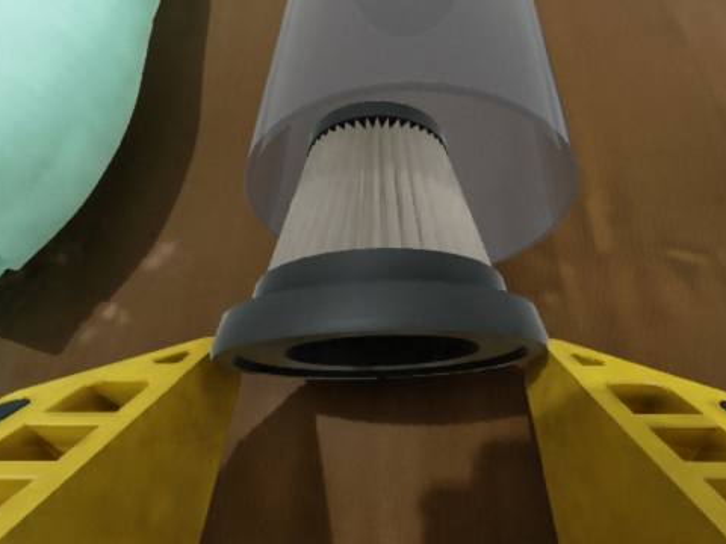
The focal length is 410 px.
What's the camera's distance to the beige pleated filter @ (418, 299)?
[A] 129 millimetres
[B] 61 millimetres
[B] 61 millimetres
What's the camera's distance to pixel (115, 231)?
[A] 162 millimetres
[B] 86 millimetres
[A] 162 millimetres
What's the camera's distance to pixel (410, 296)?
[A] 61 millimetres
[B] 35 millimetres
[A] 61 millimetres
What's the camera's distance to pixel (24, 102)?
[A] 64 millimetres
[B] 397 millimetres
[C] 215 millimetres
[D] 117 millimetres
[D] 117 millimetres
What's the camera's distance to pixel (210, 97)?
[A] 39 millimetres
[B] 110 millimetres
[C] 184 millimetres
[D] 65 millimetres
[C] 184 millimetres
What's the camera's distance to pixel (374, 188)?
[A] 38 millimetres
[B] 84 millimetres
[B] 84 millimetres
